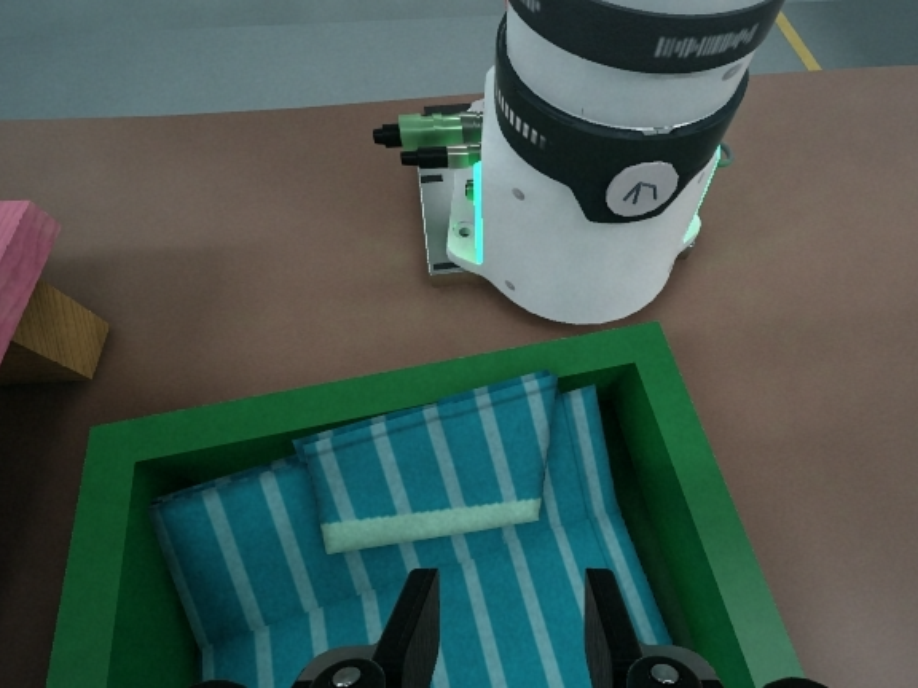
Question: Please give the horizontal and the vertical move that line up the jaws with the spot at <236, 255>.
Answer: left: 8.2 inches, up: 5.3 inches

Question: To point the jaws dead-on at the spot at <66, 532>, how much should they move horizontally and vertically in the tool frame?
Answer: left: 9.8 inches, down: 1.4 inches

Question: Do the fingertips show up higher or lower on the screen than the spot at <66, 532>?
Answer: lower

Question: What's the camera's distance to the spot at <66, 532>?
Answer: 10.2 inches

